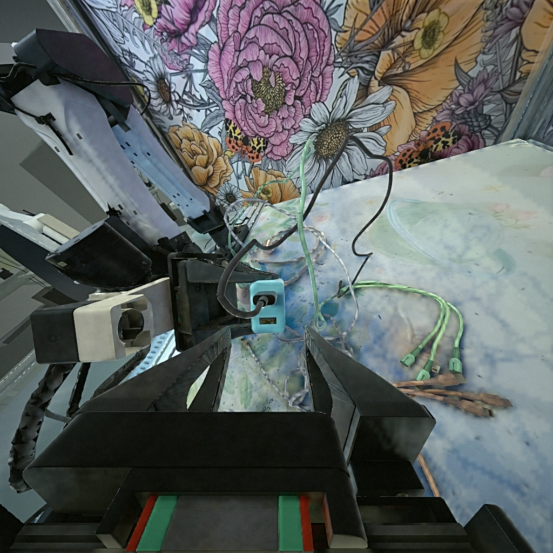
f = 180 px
For the fingers to line up with the black charging cable located at 332,165, the hand should shift 4cm to the right.
The planar move that aligns the end effector with the green charging cable located at 315,298 is 4cm to the right and 1cm up.
Aiming the tool tip at the gray charging cable located at 304,407 without moving forward requires 4cm to the right and 14cm down.
The black charging cable located at 332,165 is at a depth of 12cm.
In the eye-in-hand camera, the up/down gap between the gripper's aim and the teal plug located at 274,314 is 1cm up.
Comparing distances from the fingertips to point 310,264 and to point 422,237, the shorter one belongs to point 310,264.
